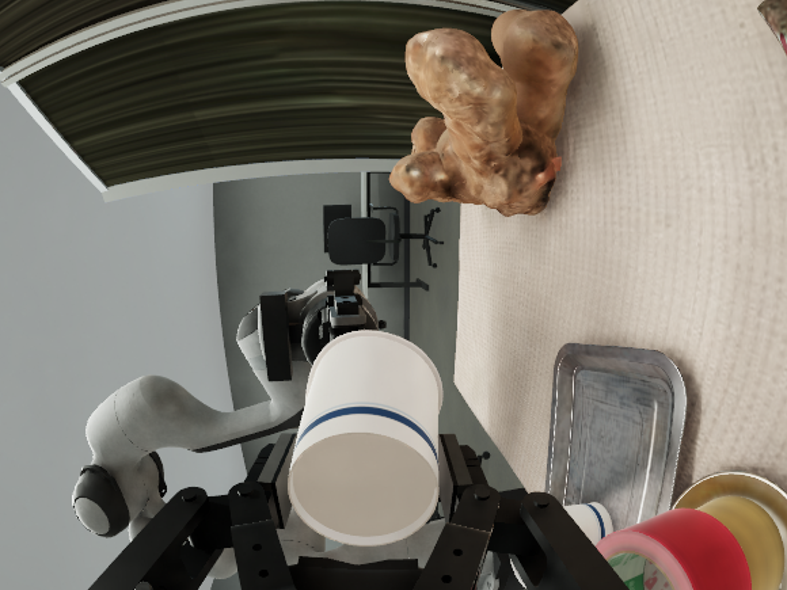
In this image, the tray at (609, 452) sits on the gripper's right.
The tray at (609, 452) has a depth from the camera of 29cm.
